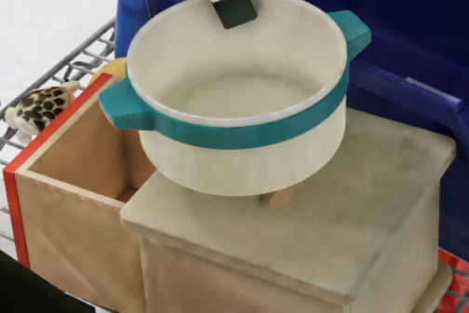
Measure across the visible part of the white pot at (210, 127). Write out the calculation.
Real size ~ 12.9 cm
Edge pixels: (126, 58), (345, 121)
Size in pixels = sqrt((345 - 126)**2 + (121 - 58)**2) = 228 px
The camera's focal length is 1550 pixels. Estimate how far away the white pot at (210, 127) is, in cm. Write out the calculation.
Depth = focal length * real size / size in pixels = 1550 * 12.9 / 228 = 87.7 cm
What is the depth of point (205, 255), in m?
0.871
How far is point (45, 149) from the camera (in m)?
0.973
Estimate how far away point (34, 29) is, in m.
2.574
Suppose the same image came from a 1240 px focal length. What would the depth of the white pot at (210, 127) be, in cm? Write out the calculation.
Depth = focal length * real size / size in pixels = 1240 * 12.9 / 228 = 70.2 cm
